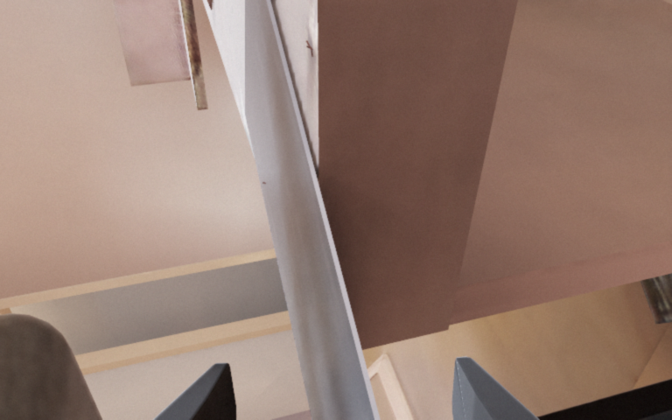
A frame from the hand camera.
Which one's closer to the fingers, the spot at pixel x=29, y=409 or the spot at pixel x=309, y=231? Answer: spot at pixel x=309, y=231
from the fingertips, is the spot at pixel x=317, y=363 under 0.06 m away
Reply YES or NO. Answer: YES.
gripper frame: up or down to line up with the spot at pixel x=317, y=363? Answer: Down.
